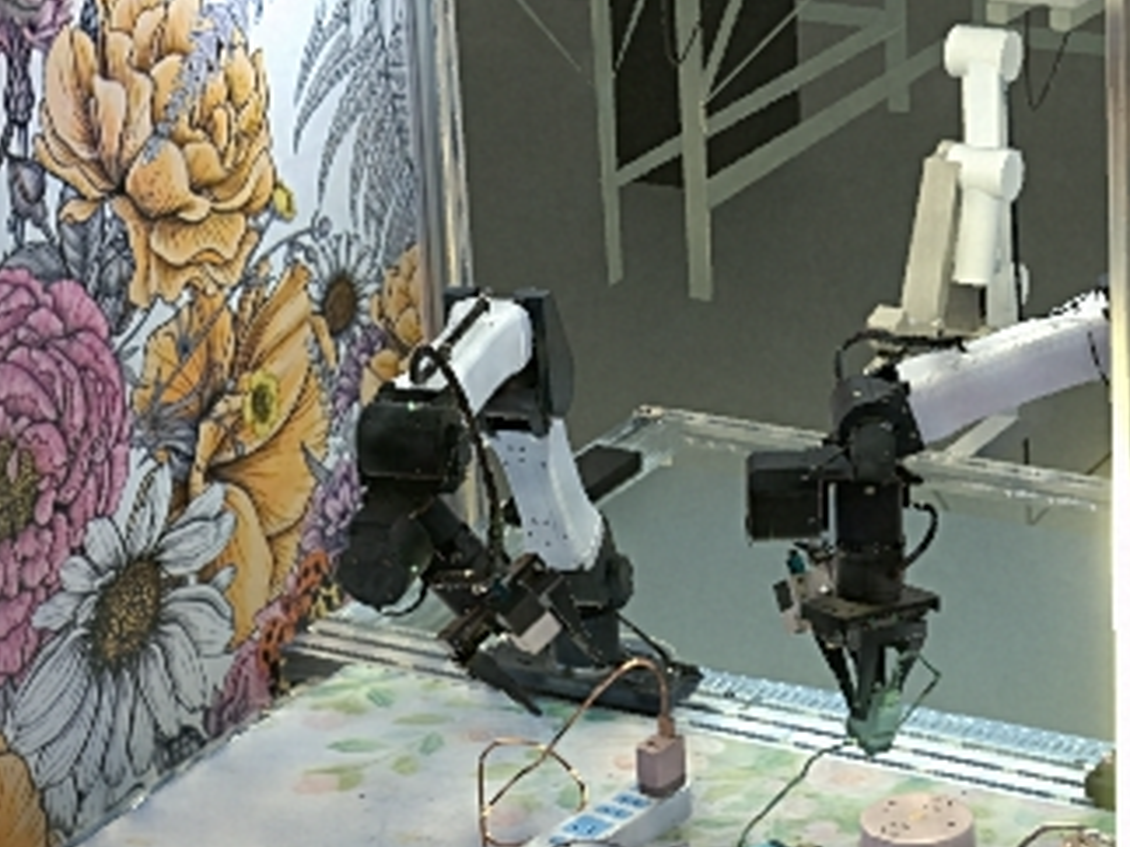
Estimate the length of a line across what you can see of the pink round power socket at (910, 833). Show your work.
Physical span ≈ 9.4 cm
Endpoints: (861, 833), (975, 833)
Span in pixels = 975 - 861 = 114 px
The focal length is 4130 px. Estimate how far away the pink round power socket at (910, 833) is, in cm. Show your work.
Depth = focal length * physical span / span in pixels = 4130 * 9.4 / 114 = 340.5 cm
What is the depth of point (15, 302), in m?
3.454
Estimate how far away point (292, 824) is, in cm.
352.7
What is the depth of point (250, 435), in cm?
378.8
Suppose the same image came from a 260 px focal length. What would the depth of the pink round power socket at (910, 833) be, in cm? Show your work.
Depth = focal length * physical span / span in pixels = 260 * 9.4 / 114 = 21.4 cm
